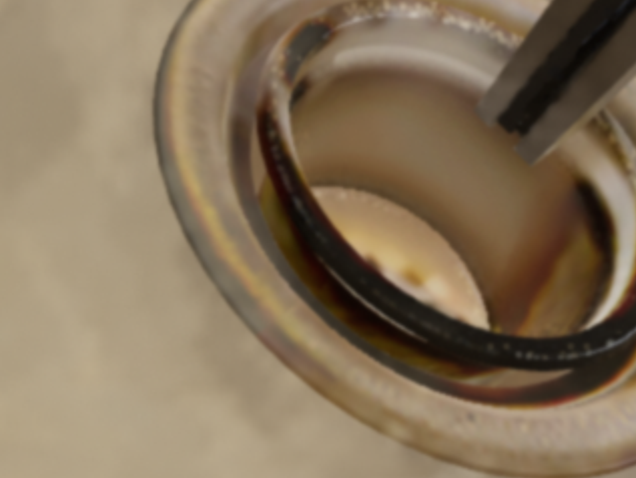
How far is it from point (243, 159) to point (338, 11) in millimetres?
34

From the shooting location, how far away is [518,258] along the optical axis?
0.243 m

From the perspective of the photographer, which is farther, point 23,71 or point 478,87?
point 478,87

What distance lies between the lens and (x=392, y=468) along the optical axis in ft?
0.558

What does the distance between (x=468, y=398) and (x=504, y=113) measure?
4.5 centimetres

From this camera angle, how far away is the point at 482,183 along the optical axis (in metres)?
0.246

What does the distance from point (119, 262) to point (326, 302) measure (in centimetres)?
4.1

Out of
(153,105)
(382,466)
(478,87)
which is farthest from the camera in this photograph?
(478,87)

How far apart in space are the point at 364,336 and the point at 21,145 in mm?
63

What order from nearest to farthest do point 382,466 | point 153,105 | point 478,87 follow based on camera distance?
point 382,466
point 153,105
point 478,87

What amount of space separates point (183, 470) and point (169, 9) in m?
0.084

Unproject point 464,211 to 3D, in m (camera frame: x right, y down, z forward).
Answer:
(0.030, -0.006, 0.251)

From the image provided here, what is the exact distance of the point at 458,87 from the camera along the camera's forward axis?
235 millimetres

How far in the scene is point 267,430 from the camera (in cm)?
16.5

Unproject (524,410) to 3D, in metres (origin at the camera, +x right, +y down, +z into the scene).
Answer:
(0.032, 0.026, 0.187)

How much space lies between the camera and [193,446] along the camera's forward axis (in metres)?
0.158

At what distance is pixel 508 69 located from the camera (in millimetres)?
188

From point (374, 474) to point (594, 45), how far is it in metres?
0.070

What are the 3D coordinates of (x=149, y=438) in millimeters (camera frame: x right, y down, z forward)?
(-22, 26, 156)

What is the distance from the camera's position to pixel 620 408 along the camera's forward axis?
7.56 inches

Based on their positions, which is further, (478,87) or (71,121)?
(478,87)

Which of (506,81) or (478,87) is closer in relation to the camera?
(506,81)

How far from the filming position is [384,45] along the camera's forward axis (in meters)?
0.227
